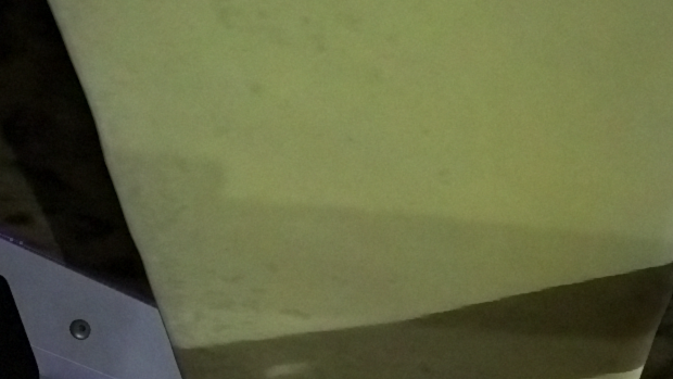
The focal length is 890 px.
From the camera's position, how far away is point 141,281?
156mm

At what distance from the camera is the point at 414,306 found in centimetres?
11.8

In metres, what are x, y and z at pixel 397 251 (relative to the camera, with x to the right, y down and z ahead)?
(0.008, 0.008, 0.110)

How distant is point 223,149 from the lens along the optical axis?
0.321 feet

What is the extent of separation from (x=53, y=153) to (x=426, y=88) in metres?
0.07

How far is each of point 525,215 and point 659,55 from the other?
0.087ft

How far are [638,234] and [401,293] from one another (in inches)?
1.24

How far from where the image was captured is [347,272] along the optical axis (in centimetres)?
11.4

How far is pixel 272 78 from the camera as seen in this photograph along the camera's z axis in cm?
9.0

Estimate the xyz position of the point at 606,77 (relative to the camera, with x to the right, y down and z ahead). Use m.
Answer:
(0.027, -0.011, 0.086)

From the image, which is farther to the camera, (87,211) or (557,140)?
(87,211)

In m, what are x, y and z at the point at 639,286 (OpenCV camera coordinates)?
(0.039, 0.012, 0.111)

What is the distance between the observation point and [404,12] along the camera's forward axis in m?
0.08

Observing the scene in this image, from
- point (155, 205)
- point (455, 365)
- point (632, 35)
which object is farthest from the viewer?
point (455, 365)

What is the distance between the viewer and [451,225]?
0.10 meters

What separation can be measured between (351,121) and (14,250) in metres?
0.27

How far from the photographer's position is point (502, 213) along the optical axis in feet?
0.34

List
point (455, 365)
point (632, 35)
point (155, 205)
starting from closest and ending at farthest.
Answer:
point (632, 35) → point (155, 205) → point (455, 365)

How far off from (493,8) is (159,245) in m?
0.05

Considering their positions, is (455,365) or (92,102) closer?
(92,102)

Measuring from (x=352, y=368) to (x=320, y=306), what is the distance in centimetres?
1.6

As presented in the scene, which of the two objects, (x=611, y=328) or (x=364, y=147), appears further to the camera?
(x=611, y=328)

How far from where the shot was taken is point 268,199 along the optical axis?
10.4cm
